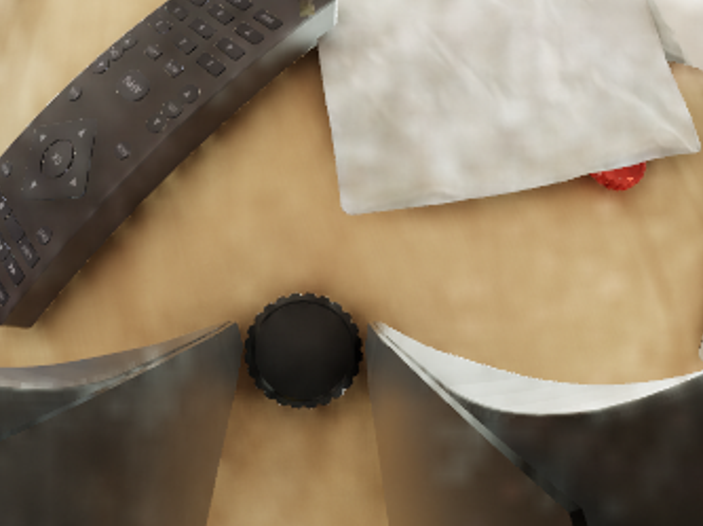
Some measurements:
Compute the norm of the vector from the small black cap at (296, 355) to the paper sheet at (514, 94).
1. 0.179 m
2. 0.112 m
2
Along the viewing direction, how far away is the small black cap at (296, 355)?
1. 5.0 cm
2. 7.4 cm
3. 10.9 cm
3
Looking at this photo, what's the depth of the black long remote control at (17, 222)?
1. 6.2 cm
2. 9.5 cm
2
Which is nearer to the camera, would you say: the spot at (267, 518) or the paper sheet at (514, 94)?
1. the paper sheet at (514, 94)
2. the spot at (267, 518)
2
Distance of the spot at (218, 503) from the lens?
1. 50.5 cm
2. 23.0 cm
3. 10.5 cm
3
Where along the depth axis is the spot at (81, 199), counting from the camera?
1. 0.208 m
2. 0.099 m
2
